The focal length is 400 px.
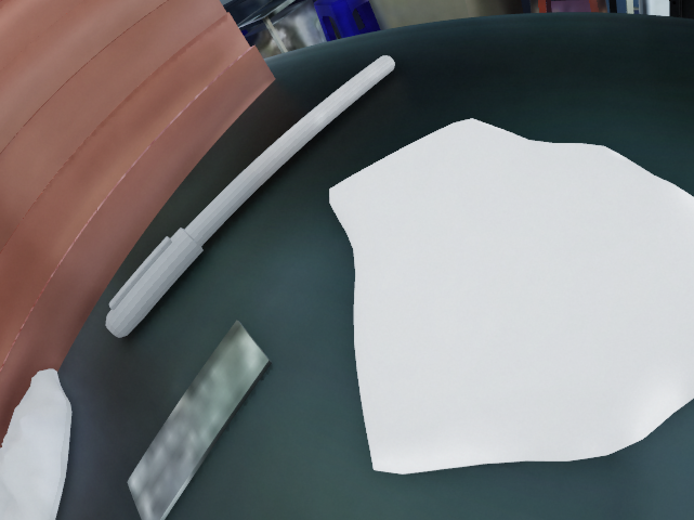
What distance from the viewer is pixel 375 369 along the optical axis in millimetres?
95

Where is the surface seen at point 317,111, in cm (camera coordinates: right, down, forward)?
(-1.4, -6.7, 17.3)

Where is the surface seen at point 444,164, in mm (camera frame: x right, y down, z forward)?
(32, -32, 126)

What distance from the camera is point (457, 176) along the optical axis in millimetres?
120

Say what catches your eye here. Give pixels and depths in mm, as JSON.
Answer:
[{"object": "white marker pen", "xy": [348, 93], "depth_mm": 177}, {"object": "white cloth", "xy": [490, 343], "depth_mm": 83}, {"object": "white wad", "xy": [26, 511], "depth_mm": 107}, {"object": "small translucent strip", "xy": [222, 390], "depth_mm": 113}]

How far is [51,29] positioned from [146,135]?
0.084m

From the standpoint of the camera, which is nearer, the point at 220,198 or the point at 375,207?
the point at 375,207

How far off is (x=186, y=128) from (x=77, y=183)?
7.3 cm

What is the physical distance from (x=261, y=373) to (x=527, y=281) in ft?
0.252

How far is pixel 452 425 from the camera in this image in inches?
3.03

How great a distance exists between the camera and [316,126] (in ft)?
0.569

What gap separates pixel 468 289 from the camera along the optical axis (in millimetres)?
93

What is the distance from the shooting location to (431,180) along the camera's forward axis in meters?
0.124

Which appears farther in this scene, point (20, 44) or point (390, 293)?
point (20, 44)

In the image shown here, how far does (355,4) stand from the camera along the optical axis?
1.638 meters

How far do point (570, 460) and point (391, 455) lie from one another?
38 millimetres

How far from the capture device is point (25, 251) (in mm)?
156
